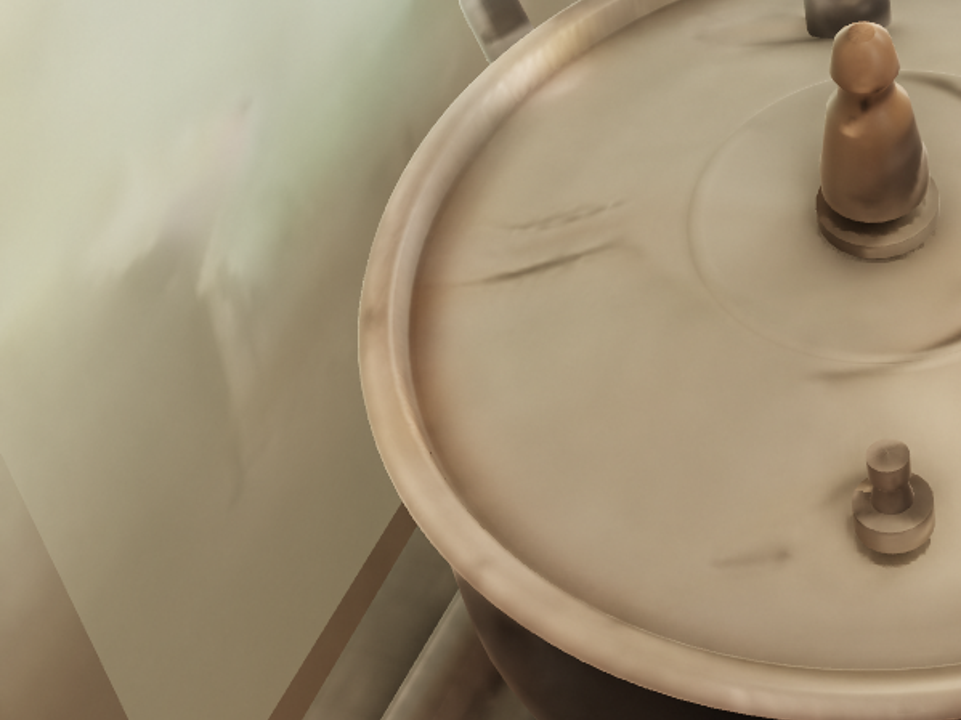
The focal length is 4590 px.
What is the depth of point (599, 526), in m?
1.01
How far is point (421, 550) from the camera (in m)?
1.19
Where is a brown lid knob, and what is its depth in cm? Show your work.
Pixel: (883, 169)
Opposite edges: (823, 140), (922, 140)
Size in the image = 922 - 823 = 99 px
Real size ≈ 2.2 cm
Distance = focal length · real size / size in the image = 4590 · 2.2 / 99 = 102.0 cm
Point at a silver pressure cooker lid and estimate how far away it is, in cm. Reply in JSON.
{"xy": [628, 472], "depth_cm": 101.4}
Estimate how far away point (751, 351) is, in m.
1.01
